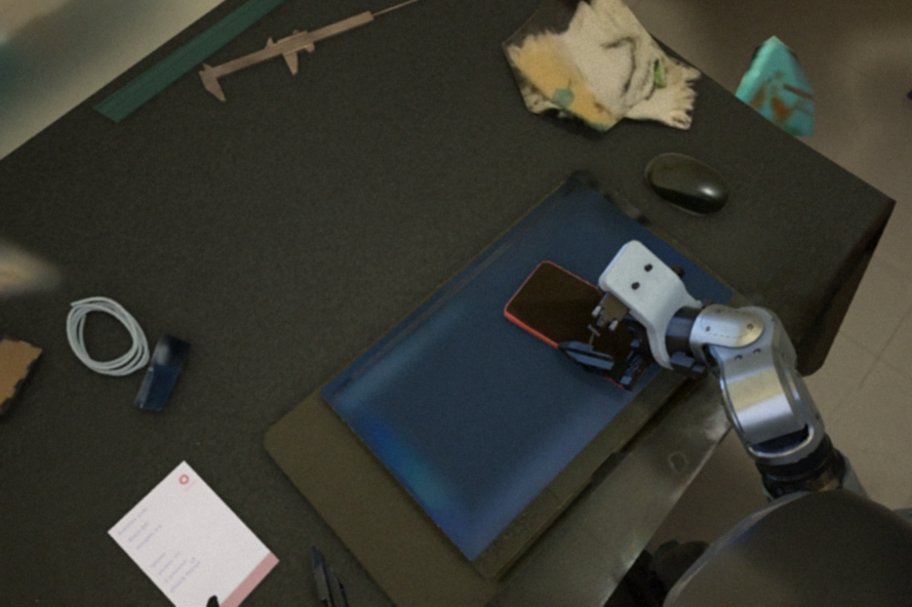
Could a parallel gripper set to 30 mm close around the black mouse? no
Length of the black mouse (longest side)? 99 mm
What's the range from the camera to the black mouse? 827 mm
